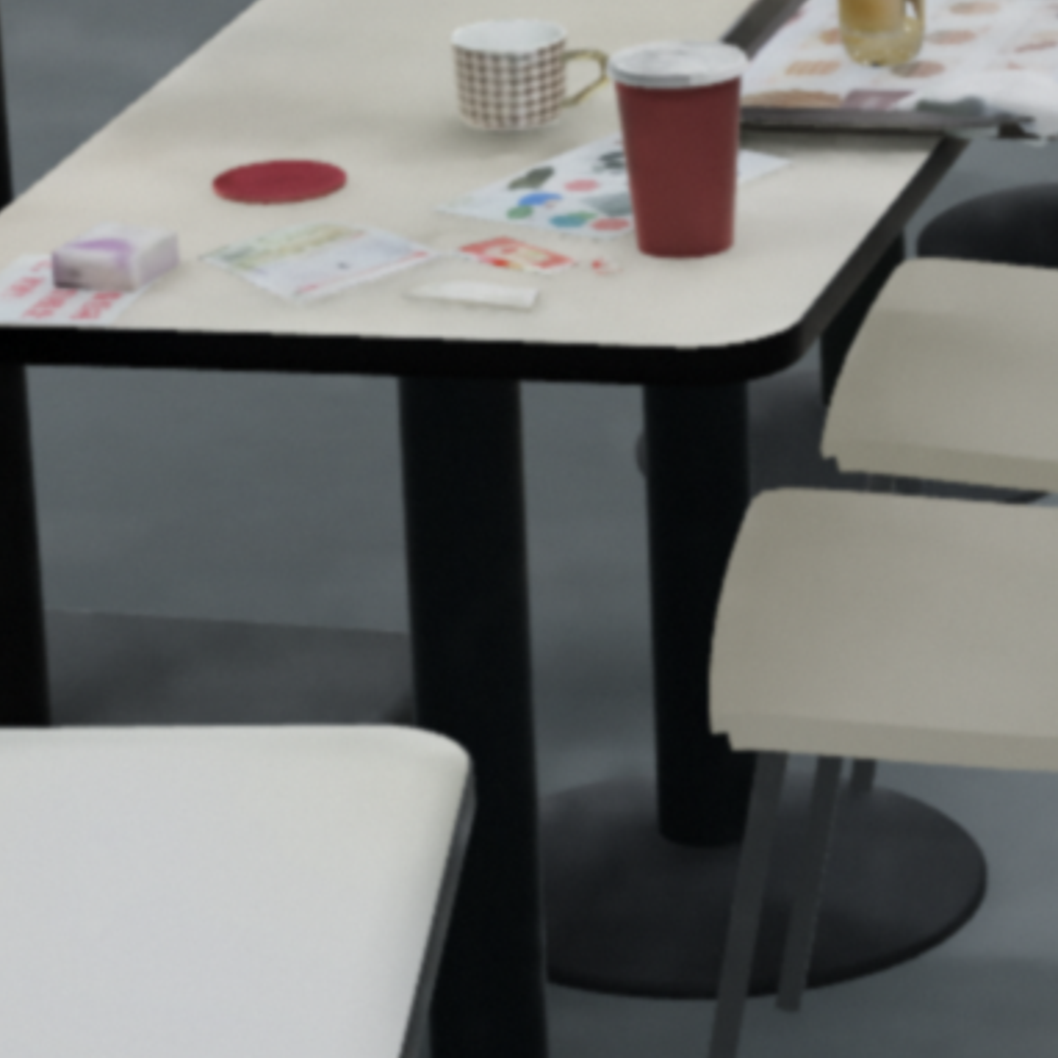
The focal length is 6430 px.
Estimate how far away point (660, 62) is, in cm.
406.9
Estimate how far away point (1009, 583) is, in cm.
439.1
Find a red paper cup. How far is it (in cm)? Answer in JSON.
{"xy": [699, 128], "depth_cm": 404.7}
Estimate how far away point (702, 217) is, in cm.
406.9
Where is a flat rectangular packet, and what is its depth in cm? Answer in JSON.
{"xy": [314, 253], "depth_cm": 410.6}
